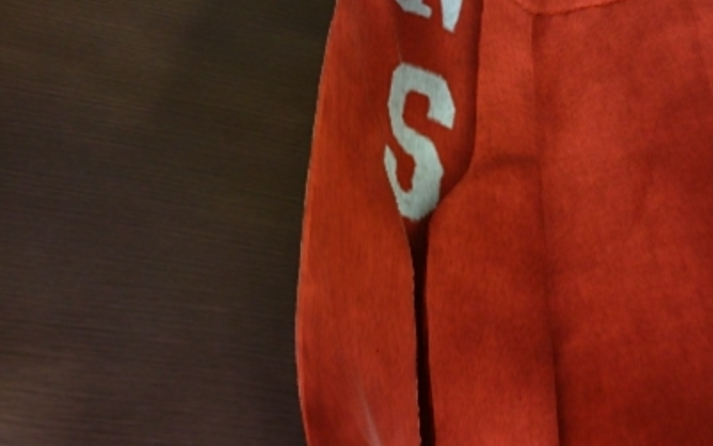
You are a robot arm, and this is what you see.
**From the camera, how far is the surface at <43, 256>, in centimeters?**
20.1 cm

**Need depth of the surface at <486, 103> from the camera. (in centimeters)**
21.9 cm

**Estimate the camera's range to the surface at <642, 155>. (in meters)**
0.207 m

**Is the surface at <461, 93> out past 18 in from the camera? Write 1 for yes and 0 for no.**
0

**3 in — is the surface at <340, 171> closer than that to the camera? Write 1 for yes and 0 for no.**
0

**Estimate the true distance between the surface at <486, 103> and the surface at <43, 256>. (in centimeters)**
13.6 cm

